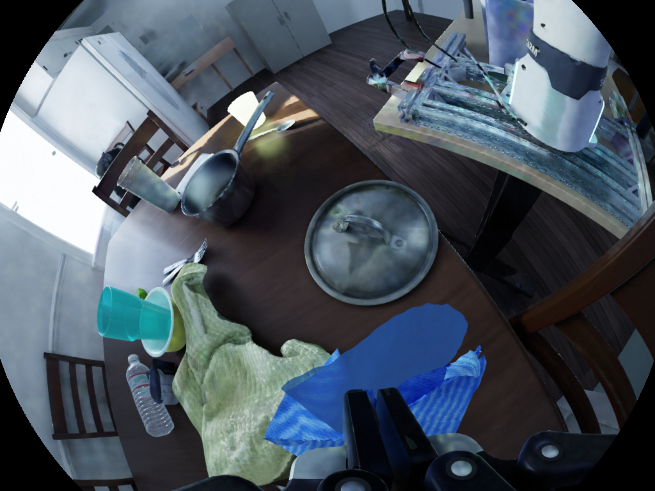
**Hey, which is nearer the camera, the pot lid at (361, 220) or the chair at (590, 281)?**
the chair

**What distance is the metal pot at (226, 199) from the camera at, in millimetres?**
385 mm

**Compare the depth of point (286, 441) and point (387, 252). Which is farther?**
point (387, 252)

